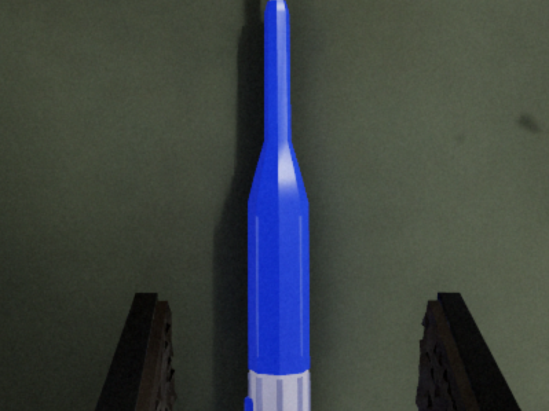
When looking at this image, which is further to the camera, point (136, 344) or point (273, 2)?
point (273, 2)

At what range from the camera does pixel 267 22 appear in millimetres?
201

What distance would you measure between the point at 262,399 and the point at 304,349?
15 mm

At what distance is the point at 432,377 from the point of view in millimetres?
151

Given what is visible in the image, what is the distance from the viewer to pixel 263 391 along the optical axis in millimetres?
200

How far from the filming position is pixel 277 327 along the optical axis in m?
0.198

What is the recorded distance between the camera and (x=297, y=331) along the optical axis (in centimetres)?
20.0

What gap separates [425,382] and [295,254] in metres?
0.052

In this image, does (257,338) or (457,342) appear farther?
(257,338)

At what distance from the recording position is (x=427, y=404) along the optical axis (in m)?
0.154

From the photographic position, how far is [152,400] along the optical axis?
131mm

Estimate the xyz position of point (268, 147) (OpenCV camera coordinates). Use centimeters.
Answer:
(-0.1, -1.4, 20.1)

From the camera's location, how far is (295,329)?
0.654 feet

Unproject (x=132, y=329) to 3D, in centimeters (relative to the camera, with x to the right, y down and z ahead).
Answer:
(-2.4, 2.1, 14.6)

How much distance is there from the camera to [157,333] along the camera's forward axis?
0.481 feet

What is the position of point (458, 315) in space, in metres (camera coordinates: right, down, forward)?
(0.033, 0.019, 0.151)

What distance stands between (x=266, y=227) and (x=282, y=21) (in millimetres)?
49

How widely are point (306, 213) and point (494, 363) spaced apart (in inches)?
2.90

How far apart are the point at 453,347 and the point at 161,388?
0.050 metres

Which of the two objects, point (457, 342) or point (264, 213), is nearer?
point (457, 342)

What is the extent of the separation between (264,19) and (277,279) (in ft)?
0.202
